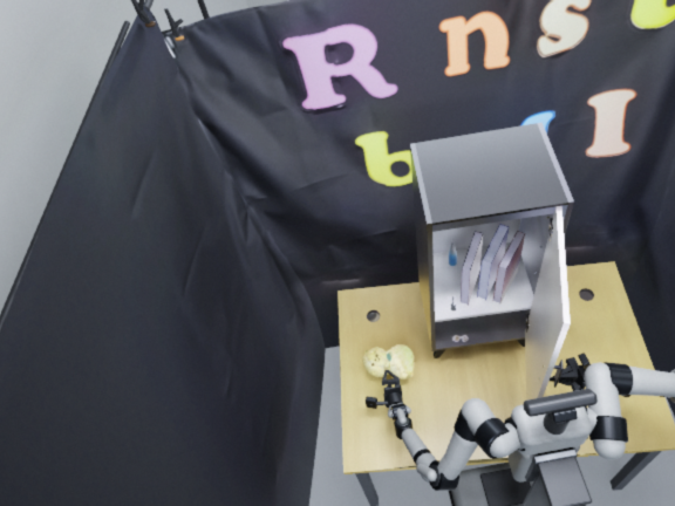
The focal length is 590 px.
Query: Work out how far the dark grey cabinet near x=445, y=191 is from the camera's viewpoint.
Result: 168 centimeters
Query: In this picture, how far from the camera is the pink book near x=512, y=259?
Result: 197 centimeters
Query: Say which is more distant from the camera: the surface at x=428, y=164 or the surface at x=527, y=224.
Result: the surface at x=527, y=224
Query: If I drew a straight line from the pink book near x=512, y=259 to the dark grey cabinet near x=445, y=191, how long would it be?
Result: 44 centimeters
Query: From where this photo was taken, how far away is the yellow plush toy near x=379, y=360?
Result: 233 centimeters
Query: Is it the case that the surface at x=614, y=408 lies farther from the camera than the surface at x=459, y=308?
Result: no
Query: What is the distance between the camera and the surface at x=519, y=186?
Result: 165 centimeters
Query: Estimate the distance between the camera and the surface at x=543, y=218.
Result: 187 centimeters
